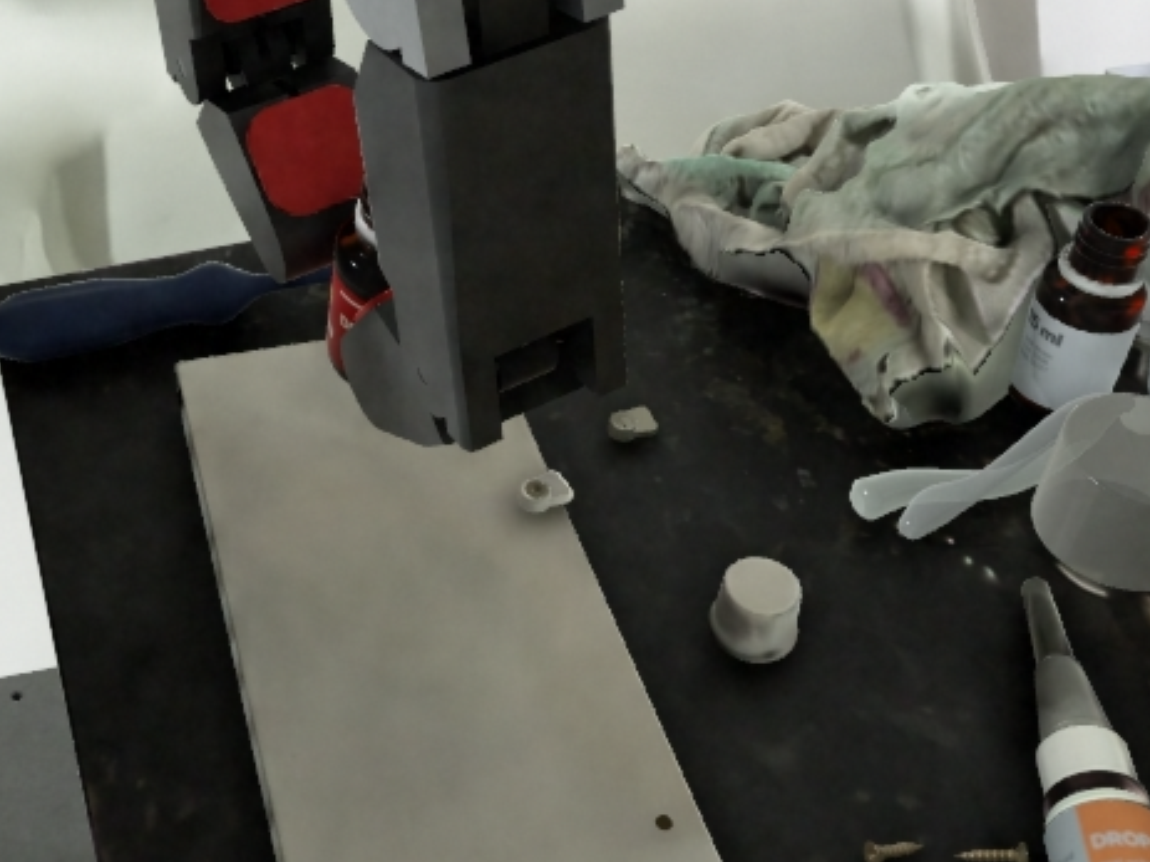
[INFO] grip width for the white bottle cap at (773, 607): 23 millimetres
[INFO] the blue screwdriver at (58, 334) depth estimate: 513 millimetres
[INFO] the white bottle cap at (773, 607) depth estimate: 428 millimetres
